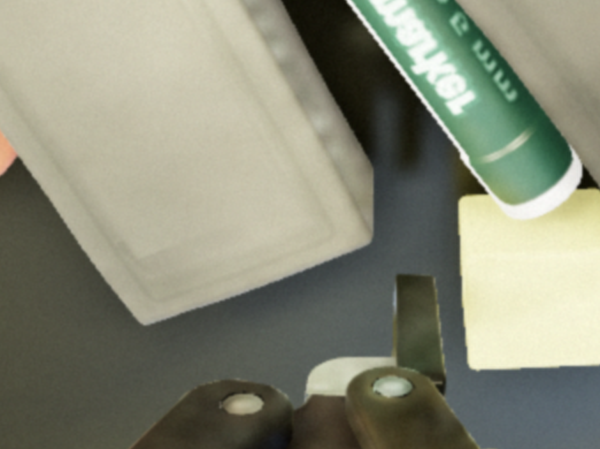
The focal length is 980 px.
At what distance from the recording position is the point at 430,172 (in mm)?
191

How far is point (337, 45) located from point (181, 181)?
0.039m

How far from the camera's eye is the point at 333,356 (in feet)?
0.719

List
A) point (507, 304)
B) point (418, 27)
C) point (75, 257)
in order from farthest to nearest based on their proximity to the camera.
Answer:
1. point (75, 257)
2. point (507, 304)
3. point (418, 27)

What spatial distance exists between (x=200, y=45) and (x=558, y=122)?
5.8 cm

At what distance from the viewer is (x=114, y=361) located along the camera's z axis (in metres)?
0.225

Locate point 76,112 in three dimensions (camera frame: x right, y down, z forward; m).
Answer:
(-0.036, -0.018, 0.160)

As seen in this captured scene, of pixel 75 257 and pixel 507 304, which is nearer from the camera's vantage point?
pixel 507 304

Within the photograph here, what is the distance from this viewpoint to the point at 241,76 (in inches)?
6.07

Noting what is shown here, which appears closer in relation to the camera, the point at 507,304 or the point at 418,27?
the point at 418,27

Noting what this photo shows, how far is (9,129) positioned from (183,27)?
35mm

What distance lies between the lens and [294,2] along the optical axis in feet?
0.570

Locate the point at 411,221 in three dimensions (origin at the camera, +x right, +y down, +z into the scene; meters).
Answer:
(0.023, -0.001, 0.198)

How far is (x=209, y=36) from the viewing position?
0.495 ft

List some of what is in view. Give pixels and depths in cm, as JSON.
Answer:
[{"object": "grey eraser", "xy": [92, 7], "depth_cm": 15.0}, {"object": "yellow block", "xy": [554, 281], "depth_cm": 17.5}]

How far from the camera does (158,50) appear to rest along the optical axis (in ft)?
0.501

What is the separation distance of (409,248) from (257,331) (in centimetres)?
4.0

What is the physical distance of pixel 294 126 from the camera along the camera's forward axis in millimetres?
158
